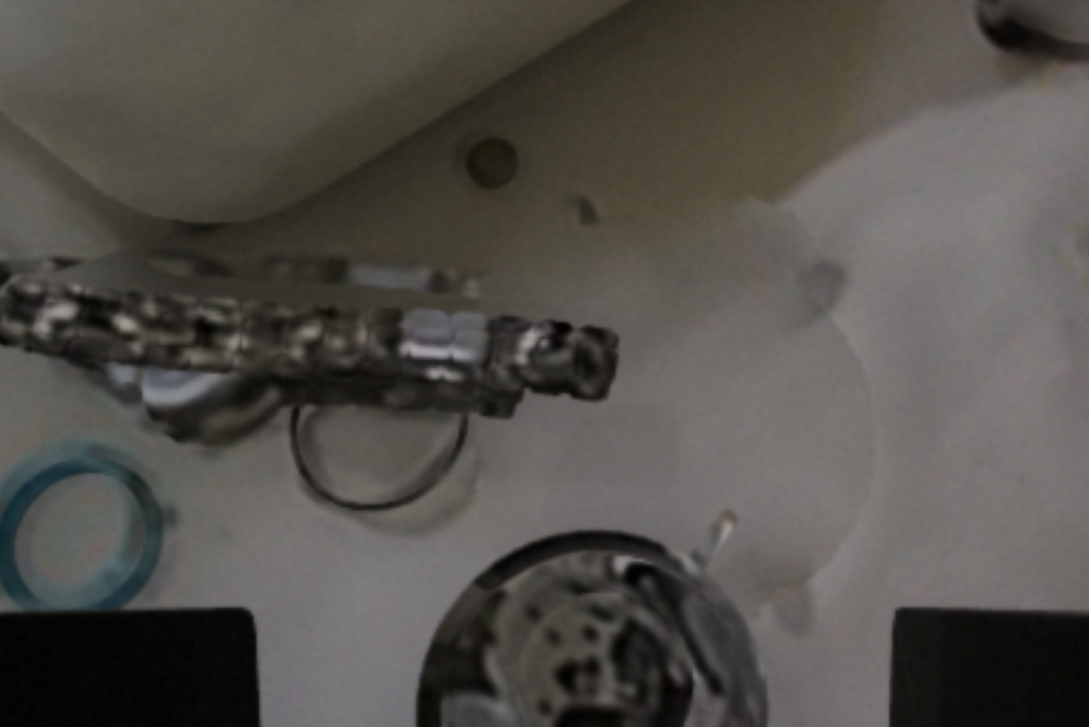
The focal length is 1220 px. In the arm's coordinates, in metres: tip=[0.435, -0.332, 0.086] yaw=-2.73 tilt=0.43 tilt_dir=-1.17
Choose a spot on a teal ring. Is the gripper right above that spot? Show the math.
Teal ring: at (149, 560)
Going straight down, the gripper lands at: (601, 687)
Gap right in the picture ≈ -0.050 m
Gap up in the picture ≈ 0.013 m
Picture right, in the arm's axes = (cos(yaw), sin(yaw)) = (cos(-2.73), sin(-2.73)) = (-0.916, -0.400)
Picture up, in the arm's axes = (-sin(yaw), cos(yaw)) = (0.400, -0.916)
Move = gap right * picture right + gap up * picture up = -0.050 * (-0.916, -0.400) + 0.013 * (0.400, -0.916) = (0.051, 0.008) m
Target = tip + move = (0.435, -0.332) + (0.051, 0.008) = (0.486, -0.324) m
Length of the move = sqrt(0.051^2 + 0.008^2) = 0.052 m
Lined up (within 0.02 m)? 0.052 >= 0.02, so no
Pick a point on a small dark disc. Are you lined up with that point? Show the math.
Small dark disc: at (500, 166)
Going straight down, the gripper lands at: (601, 687)
Gap right in the picture ≈ -0.014 m
Gap up in the picture ≈ 0.061 m
Picture right, in the arm's axes = (cos(yaw), sin(yaw)) = (cos(-2.73), sin(-2.73)) = (-0.916, -0.400)
Picture up, in the arm's axes = (-sin(yaw), cos(yaw)) = (0.400, -0.916)
Move = gap right * picture right + gap up * picture up = -0.014 * (-0.916, -0.400) + 0.061 * (0.400, -0.916) = (0.037, -0.050) m
Target = tip + move = (0.435, -0.332) + (0.037, -0.050) = (0.472, -0.382) m
Length of the move = sqrt(0.037^2 + (-0.050)^2) = 0.062 m
Lined up (within 0.02 m)? 0.062 >= 0.02, so no
